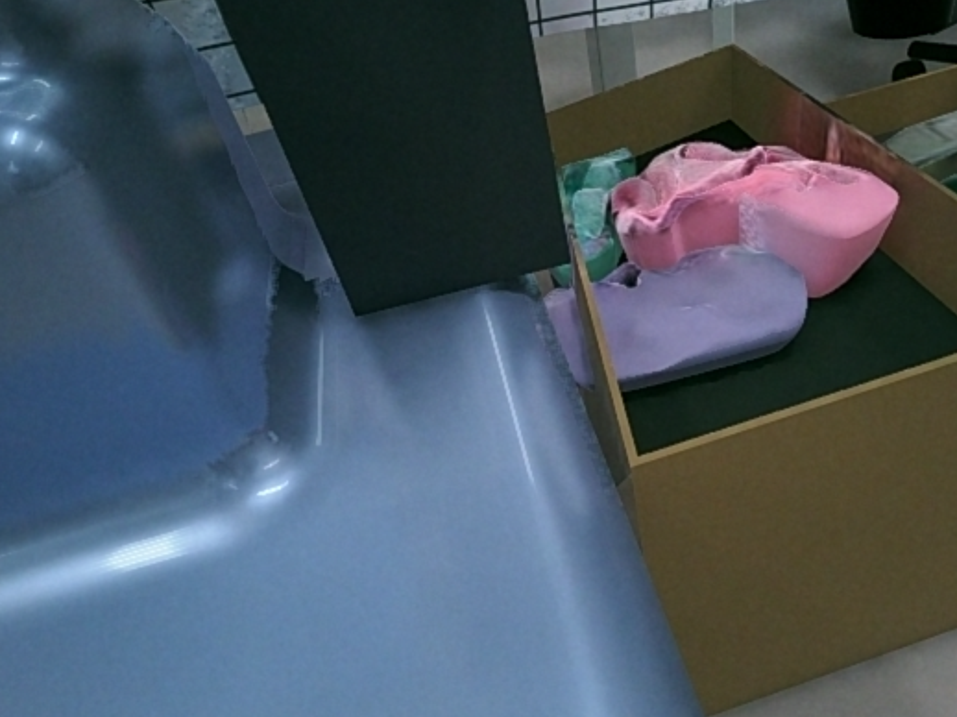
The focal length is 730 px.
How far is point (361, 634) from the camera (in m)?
0.295
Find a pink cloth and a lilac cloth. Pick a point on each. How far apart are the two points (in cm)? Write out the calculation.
Pink cloth: at (839, 218), depth ≈ 50.0 cm
Lilac cloth: at (762, 294), depth ≈ 51.8 cm
Gap across the image ≈ 6.9 cm
Depth gap = 51.8 − 50.0 = 1.8 cm
Straight-line distance = √(gap across the image² + depth gap²) = √(6.9² + 1.8²) = 7.1 cm
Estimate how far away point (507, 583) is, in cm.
30.1
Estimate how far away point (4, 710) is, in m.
0.298
